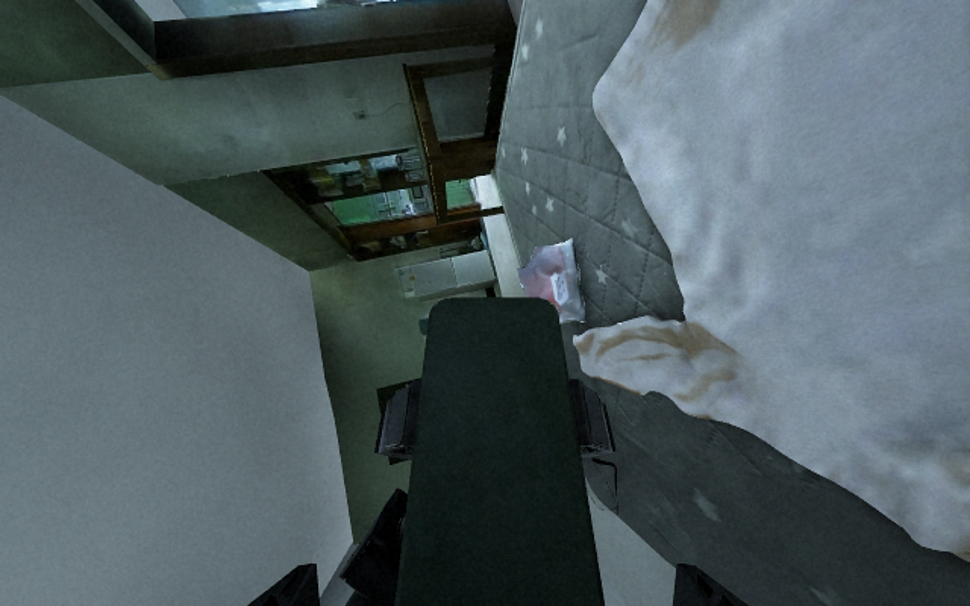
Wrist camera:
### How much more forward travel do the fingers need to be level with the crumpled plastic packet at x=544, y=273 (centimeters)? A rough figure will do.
The remaining forward travel before the fingers are even with the crumpled plastic packet at x=544, y=273 is 30 centimeters.

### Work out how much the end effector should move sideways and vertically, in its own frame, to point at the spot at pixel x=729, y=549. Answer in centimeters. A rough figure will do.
The sideways and vertical offset from the gripper's axis to the spot at pixel x=729, y=549 is 20 centimeters to the right and 14 centimeters down.

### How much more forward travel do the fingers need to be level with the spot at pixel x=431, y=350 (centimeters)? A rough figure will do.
The remaining forward travel before the fingers are even with the spot at pixel x=431, y=350 is 5 centimeters.

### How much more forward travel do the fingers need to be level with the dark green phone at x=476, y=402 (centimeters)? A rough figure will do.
The remaining forward travel before the fingers are even with the dark green phone at x=476, y=402 is 4 centimeters.

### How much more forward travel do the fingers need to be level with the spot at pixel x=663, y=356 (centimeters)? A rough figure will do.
The remaining forward travel before the fingers are even with the spot at pixel x=663, y=356 is 17 centimeters.

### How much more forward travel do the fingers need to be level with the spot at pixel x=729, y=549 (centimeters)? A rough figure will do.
The remaining forward travel before the fingers are even with the spot at pixel x=729, y=549 is 13 centimeters.

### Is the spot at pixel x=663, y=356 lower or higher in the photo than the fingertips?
In the photo, the spot at pixel x=663, y=356 appears higher than the fingertips.

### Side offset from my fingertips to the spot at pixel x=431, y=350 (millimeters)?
The left/right displacement of the spot at pixel x=431, y=350 relative to the tool tip is 28 millimeters to the left.

